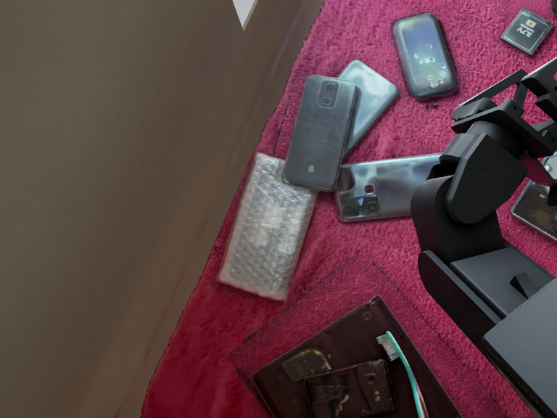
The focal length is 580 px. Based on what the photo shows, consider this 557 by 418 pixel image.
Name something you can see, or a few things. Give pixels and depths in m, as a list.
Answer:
- dark grey phone battery (519,35): 0.758 m
- bubble wrapped package (268,271): 0.724 m

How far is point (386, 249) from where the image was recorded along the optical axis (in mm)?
723

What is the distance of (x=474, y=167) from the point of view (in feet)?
1.69

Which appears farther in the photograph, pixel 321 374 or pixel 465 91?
pixel 465 91

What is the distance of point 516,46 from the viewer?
0.76 metres

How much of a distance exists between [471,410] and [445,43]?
466 millimetres

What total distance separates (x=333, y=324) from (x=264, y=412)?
0.14m

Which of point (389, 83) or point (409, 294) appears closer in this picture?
point (409, 294)

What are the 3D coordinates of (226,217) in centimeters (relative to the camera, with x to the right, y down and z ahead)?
(-6.8, 1.1, 76.1)

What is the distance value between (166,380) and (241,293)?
142 millimetres

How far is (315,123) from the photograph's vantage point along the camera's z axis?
755 mm

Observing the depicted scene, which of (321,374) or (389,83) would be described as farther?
(389,83)

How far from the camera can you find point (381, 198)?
0.73 m

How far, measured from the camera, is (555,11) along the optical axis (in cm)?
76.2

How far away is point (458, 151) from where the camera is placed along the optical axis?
0.53 meters

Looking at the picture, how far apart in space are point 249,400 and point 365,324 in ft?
0.56

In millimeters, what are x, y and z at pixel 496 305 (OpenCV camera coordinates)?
(168, 74, 446)

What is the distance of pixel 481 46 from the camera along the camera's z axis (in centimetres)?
76.7
